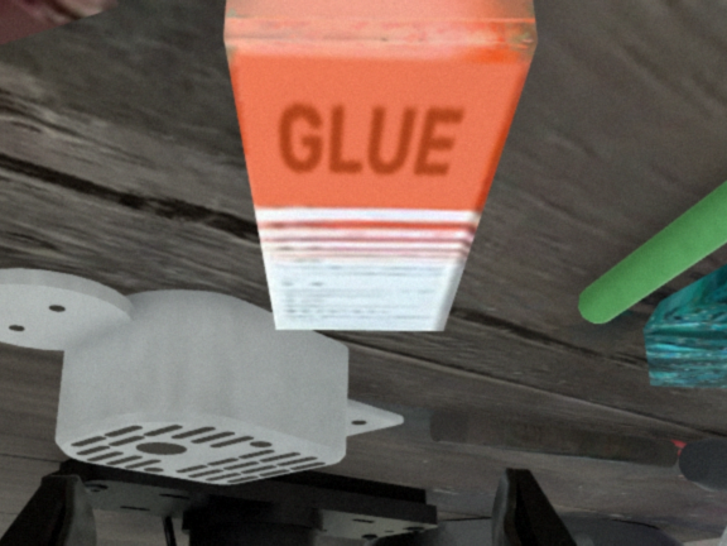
Input: Give me the difference in range between the point at (152, 362) and the point at (470, 47), the first being farther. A rough figure will do.
Output: Estimated 11 centimeters.
Input: Tell me how far into the scene the point at (417, 171) sits, measured from the camera. A rough figure will do.
Output: Roughly 13 centimeters.
Input: Which one's further back, the point at (332, 458) or the white vented cover near (195, 377)?
Output: the point at (332, 458)
Input: Range to the point at (263, 58)? A rough figure will do.
Output: Roughly 11 centimeters from the viewpoint.
